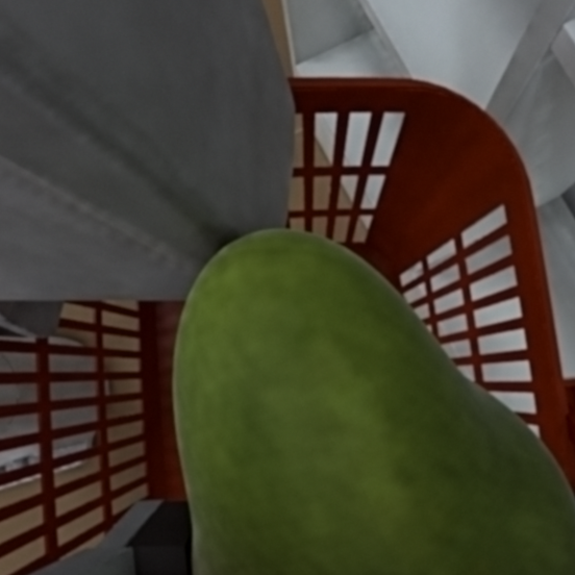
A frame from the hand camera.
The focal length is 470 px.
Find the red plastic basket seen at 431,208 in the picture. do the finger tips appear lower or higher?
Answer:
Lower.
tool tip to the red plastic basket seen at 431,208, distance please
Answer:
About 12.3 cm.
